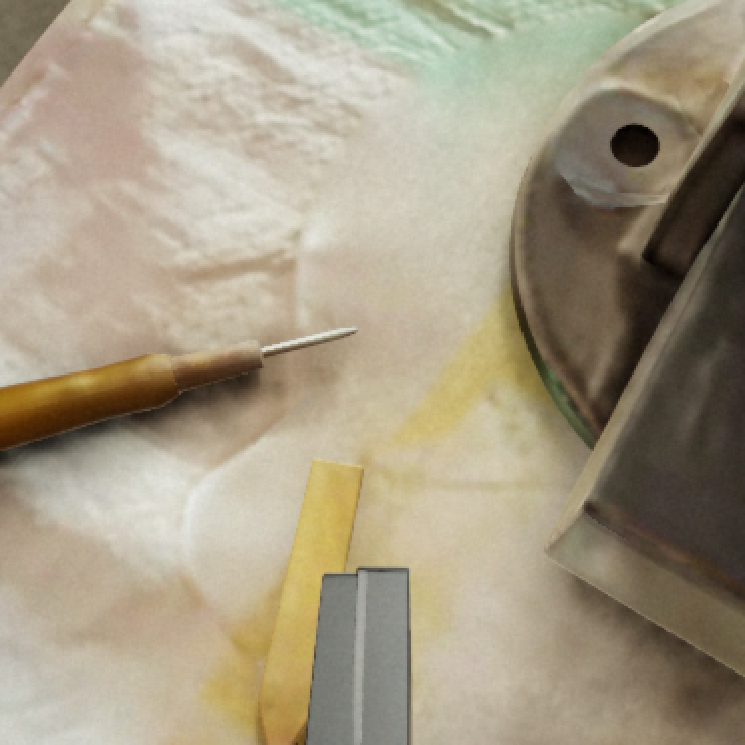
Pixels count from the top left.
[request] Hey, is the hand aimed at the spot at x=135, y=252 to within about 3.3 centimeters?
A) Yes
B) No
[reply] B
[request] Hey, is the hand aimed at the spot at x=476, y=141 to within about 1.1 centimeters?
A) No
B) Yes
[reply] A
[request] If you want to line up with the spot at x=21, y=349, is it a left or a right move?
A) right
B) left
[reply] B
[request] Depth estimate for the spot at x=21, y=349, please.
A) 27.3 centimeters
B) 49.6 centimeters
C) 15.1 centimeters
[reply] A
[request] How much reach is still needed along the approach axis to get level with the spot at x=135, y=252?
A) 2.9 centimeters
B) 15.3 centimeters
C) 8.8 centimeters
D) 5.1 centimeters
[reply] B
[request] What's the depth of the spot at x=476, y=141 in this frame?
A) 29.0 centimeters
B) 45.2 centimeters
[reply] A
